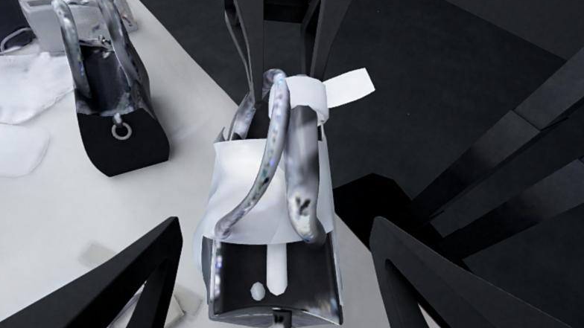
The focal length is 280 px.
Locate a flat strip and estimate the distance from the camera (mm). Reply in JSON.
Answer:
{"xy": [190, 302], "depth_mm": 355}

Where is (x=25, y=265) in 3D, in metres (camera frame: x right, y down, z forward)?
(-0.347, 0.132, 0.339)

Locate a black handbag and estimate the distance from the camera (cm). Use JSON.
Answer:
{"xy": [117, 104], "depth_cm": 36.4}

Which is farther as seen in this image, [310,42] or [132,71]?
[132,71]

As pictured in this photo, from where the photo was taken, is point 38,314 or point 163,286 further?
point 163,286

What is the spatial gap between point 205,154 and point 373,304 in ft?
1.146

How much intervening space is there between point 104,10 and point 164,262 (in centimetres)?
35.5

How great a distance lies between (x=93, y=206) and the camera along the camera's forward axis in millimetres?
398

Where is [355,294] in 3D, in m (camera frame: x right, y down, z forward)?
(0.084, 0.178, 0.404)

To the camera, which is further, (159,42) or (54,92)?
(159,42)

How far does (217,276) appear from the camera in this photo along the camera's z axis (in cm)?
16.8

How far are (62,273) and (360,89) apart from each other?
42.8 centimetres

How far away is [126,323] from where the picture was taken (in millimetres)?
329

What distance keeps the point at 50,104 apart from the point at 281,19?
53.5 cm

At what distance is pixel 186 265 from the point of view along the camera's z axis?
38.0 centimetres

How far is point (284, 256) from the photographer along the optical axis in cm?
19.4

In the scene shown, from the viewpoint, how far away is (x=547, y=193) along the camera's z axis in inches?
16.83

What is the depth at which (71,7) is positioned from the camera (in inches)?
21.37

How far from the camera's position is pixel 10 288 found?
323 millimetres
